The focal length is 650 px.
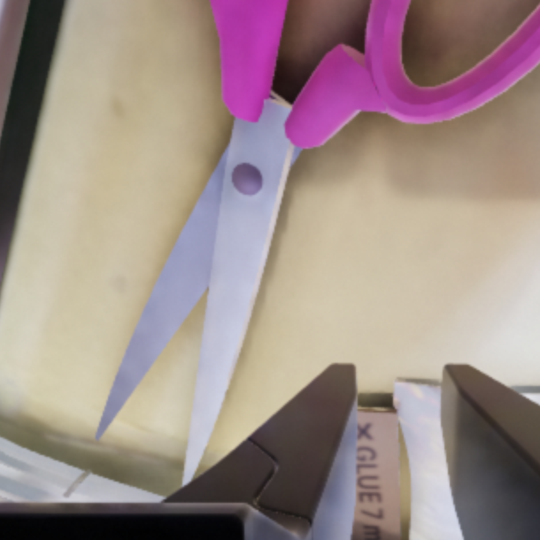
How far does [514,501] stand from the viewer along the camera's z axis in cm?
7.1

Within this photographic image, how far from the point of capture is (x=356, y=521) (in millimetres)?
216

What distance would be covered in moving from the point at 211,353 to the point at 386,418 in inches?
2.18

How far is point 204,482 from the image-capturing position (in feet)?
0.212

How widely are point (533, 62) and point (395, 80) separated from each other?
29 mm

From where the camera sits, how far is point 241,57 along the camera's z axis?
146mm

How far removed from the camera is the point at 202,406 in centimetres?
20.3

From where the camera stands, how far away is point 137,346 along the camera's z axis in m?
0.205

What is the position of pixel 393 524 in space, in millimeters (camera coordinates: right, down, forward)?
(41, 84, 214)

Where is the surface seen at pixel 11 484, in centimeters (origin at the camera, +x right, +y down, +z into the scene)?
(-7.4, 6.2, 20.4)

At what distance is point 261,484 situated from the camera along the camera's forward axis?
6.4 centimetres

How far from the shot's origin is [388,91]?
0.447 ft

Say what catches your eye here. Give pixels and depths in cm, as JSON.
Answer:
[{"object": "pink scissors", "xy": [220, 254], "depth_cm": 17.7}]
